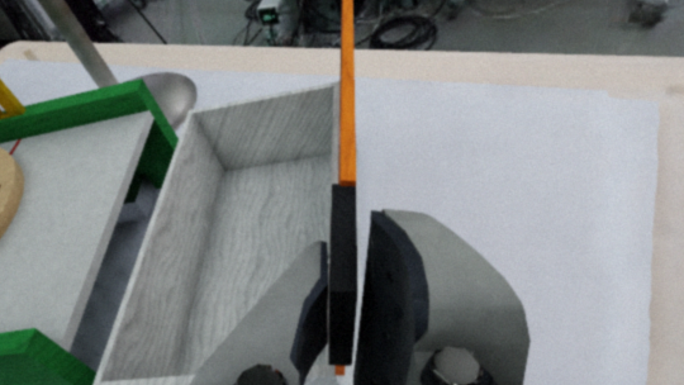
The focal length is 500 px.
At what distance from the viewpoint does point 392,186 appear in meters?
0.36

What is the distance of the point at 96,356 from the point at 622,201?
35.1 cm

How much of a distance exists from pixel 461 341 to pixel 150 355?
23.3cm

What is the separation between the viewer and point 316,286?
0.11m

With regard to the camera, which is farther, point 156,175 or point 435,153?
point 156,175

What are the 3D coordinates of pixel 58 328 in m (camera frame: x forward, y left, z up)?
(0.243, 0.140, -0.068)

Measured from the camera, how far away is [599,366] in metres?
0.25

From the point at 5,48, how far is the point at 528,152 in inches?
32.23

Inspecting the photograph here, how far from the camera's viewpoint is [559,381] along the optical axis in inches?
9.96

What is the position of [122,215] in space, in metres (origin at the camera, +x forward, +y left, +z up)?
(0.398, 0.178, -0.019)

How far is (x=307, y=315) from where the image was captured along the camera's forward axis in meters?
0.10

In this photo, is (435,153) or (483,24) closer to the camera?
(435,153)

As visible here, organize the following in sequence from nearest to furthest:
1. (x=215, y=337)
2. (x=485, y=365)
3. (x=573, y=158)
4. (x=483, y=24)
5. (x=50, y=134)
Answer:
1. (x=485, y=365)
2. (x=215, y=337)
3. (x=573, y=158)
4. (x=50, y=134)
5. (x=483, y=24)

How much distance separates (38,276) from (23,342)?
6.1 cm

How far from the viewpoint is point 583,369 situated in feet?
0.83

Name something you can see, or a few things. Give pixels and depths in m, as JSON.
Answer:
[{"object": "steel utensil stand", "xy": [57, 15], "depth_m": 0.421}]

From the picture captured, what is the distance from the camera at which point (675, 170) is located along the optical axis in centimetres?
34.8

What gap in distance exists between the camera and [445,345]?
0.09 metres
